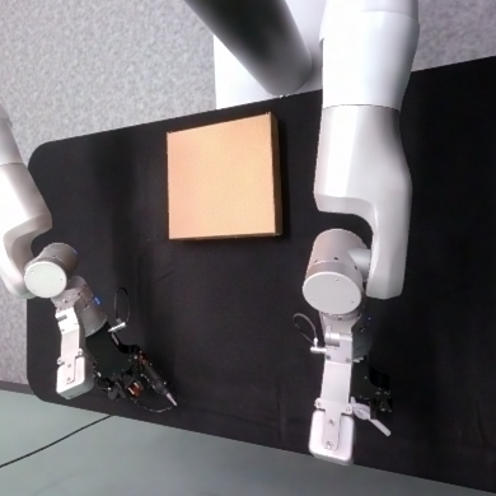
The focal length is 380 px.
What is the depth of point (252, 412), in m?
0.661
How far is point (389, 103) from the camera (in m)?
0.365
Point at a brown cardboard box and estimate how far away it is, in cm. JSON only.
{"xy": [216, 199], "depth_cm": 66.3}
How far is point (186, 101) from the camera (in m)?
1.622
